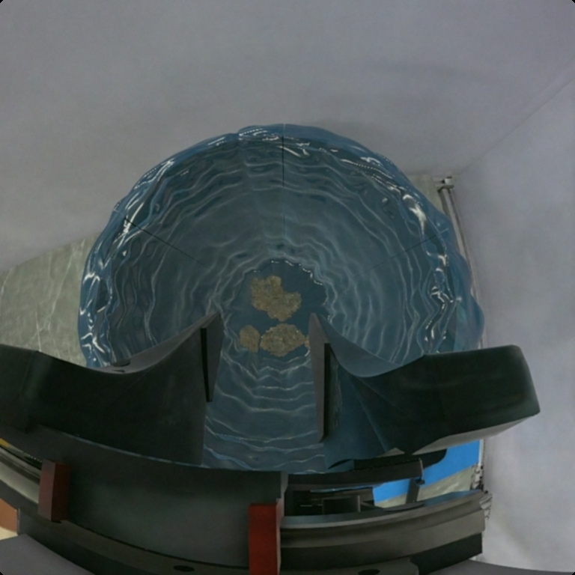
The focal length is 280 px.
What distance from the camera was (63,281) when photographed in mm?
420

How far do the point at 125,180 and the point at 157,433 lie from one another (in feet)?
1.12

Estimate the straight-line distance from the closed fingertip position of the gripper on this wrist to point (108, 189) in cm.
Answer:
31.8

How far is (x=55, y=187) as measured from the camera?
251 mm

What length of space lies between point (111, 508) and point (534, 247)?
19.37 inches

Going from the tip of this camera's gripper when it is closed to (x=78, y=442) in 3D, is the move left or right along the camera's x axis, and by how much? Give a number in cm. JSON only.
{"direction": "left", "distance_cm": 1.7}

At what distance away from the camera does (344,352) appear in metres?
0.09

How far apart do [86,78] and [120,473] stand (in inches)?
9.95

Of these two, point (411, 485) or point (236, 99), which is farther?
point (411, 485)

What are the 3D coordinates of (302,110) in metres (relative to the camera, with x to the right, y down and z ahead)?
(0.016, -0.183, 0.248)

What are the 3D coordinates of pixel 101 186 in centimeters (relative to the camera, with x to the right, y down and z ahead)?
(-24.5, -13.3, 29.4)

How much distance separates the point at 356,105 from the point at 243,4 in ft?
0.55

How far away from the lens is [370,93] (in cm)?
22.7

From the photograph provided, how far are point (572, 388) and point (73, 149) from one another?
0.70 m

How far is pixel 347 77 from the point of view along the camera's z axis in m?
0.20

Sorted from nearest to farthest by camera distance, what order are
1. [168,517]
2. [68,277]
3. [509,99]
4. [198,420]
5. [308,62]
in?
1. [168,517]
2. [198,420]
3. [308,62]
4. [509,99]
5. [68,277]

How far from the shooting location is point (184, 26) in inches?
4.77

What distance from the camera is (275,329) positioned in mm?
353

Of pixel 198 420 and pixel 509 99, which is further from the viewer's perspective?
pixel 509 99

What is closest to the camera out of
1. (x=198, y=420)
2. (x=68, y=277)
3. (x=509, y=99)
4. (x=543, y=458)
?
(x=198, y=420)

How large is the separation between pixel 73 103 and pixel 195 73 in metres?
0.11

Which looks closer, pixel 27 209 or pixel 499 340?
pixel 27 209

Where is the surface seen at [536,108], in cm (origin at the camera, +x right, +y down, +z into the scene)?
(33.7, -24.1, 21.1)

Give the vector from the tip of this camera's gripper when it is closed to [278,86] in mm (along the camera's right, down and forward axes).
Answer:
(3, -194, 66)

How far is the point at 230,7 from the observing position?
0.11 meters

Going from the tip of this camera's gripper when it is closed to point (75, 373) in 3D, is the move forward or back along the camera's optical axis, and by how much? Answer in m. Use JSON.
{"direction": "back", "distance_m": 0.100}

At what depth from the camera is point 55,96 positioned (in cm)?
13.2
